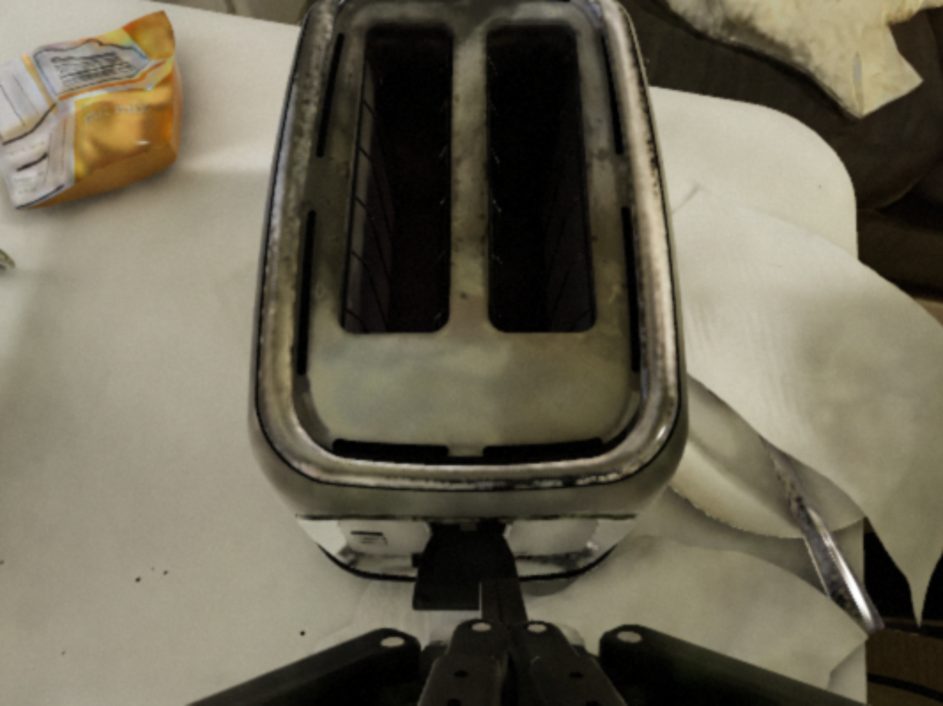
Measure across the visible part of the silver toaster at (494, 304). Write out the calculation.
Physical span ≈ 13.6 cm
Edge pixels: (254, 304), (681, 304)
Span in the image = 681 - 254 = 427 px
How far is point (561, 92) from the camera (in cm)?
26.6
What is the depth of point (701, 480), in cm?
34.1
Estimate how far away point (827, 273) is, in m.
0.388
